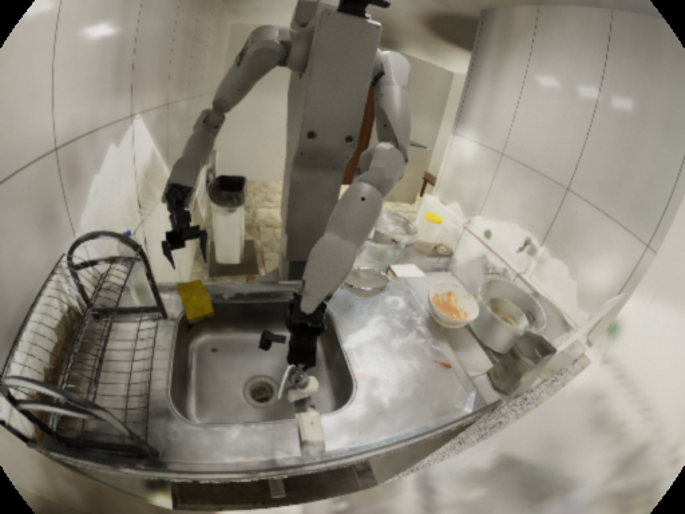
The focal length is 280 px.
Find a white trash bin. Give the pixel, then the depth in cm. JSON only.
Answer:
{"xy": [230, 206], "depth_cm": 189.5}

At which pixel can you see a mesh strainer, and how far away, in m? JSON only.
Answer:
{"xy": [376, 285], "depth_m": 0.857}

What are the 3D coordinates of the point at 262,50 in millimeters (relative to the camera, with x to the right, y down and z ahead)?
(-229, -593, 615)

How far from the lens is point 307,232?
3.326 ft

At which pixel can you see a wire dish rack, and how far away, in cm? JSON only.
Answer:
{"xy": [87, 407], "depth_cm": 20.0}

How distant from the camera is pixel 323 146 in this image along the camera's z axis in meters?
0.78

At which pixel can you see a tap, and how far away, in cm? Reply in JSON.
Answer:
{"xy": [309, 438], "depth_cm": 28.4}

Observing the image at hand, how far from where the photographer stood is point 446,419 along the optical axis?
516 millimetres

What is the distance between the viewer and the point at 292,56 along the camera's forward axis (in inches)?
25.87

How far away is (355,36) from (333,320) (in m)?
0.80

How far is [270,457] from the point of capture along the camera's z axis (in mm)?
400

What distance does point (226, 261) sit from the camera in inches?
86.11

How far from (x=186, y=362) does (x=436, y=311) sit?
2.272ft

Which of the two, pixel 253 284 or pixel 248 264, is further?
pixel 248 264

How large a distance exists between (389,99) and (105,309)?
989 millimetres

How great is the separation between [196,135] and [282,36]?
1.474 feet

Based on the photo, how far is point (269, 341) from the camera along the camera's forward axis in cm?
60.8

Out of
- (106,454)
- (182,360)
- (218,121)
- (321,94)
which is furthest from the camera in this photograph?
(218,121)

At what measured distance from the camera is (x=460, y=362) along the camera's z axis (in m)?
0.66

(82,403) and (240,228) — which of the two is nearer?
(82,403)

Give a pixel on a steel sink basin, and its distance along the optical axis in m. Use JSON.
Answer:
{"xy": [178, 400], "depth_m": 0.487}

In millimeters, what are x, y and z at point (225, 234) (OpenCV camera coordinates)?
(-923, -174, 2040)
